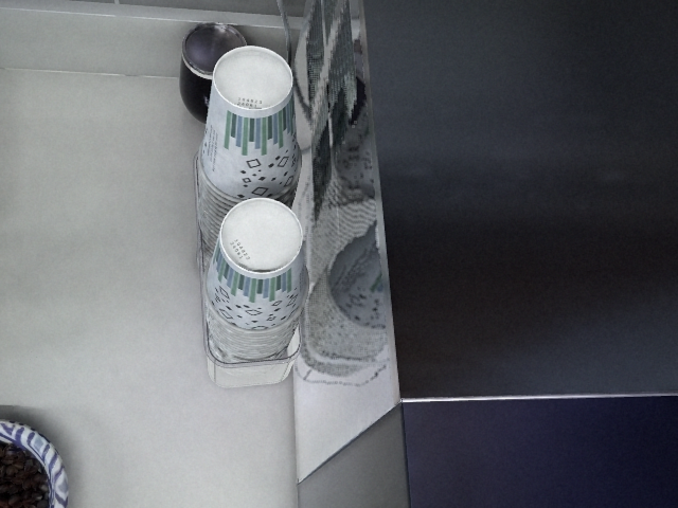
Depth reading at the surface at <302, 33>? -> 734 millimetres.
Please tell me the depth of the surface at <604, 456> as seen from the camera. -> 341 millimetres.
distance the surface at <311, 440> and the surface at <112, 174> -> 416 millimetres.
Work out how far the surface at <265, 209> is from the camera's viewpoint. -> 515 millimetres.
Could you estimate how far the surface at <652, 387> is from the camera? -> 358 millimetres.
